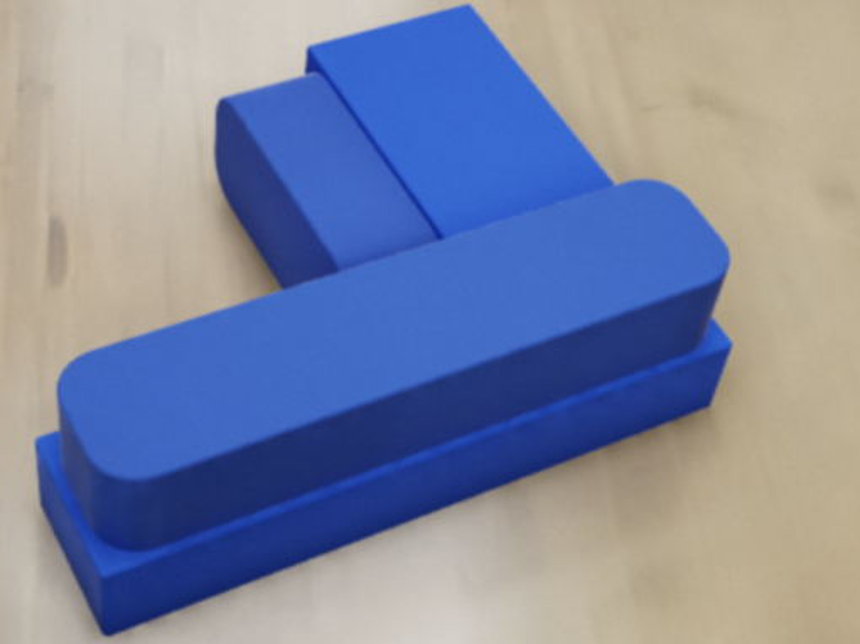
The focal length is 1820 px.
How long is the blue joined blocks near [574, 295], as best you can tell in millimetres? Digits only.
Answer: 129
What's the depth to the blue joined blocks near [574, 295] in millimetres? Digits only.
Answer: 321
